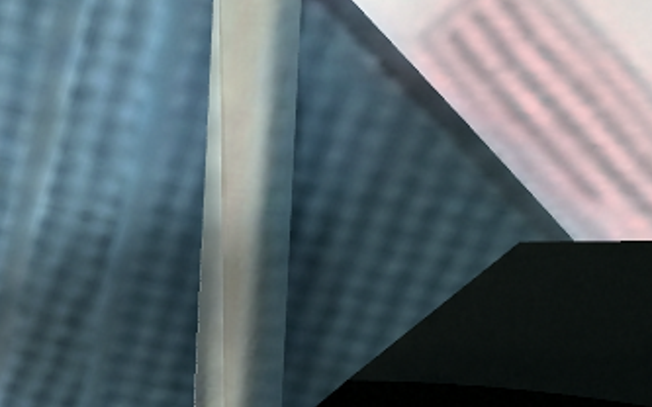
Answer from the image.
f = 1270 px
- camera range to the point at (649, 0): 13.5 centimeters
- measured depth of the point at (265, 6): 12.8 centimeters
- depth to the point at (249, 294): 14.7 centimeters
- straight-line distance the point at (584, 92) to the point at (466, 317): 12.4 centimeters
